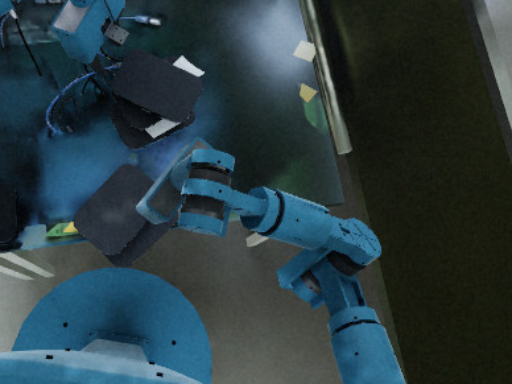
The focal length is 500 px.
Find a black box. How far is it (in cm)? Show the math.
Position in the image: (151, 74)
Endpoints: (118, 68), (194, 104)
Size in the image = sqrt((194 - 118)**2 + (104 - 68)**2) = 84 px
Actual size ~ 16.3 cm
Distance from the camera = focal length * actual size / size in the image = 500 * 16.3 / 84 = 97.0 cm
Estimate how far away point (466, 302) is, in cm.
111.4
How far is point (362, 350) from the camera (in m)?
0.68
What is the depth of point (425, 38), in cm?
126.8
